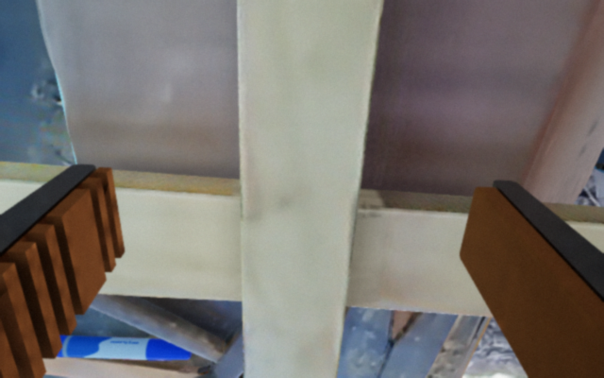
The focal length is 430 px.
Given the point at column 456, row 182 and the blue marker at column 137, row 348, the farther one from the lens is the blue marker at column 137, row 348.
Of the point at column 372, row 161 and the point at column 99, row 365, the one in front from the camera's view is the point at column 372, row 161.
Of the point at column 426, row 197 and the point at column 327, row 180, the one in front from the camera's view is the point at column 327, row 180.
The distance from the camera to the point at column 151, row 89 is 15.2 cm.
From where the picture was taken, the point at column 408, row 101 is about 15.3 cm away.
